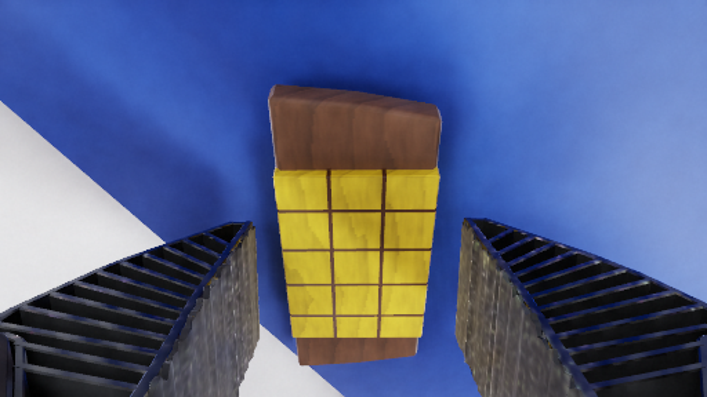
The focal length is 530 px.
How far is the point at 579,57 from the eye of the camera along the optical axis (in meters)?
0.091

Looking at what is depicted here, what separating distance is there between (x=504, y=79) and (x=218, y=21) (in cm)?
5.0

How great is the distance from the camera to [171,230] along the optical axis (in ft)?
0.379

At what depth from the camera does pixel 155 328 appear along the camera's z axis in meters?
0.067

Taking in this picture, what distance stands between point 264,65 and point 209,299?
4.2cm

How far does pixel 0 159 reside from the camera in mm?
108

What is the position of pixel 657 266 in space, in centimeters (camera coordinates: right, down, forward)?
(7.0, 1.6, 12.2)

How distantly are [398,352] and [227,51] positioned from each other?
3.17 inches

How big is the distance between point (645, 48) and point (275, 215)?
0.076 m

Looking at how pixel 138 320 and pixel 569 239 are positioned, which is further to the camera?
pixel 569 239

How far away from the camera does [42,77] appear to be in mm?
94

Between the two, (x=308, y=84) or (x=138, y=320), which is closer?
(x=138, y=320)

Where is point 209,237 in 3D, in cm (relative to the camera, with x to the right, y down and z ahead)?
(-2.5, 0.7, 9.3)

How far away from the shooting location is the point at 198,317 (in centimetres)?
6.8

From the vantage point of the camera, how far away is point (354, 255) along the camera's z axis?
0.106 metres

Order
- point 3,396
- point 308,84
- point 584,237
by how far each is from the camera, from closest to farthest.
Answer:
point 3,396 → point 308,84 → point 584,237

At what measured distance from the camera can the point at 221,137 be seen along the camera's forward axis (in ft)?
0.331
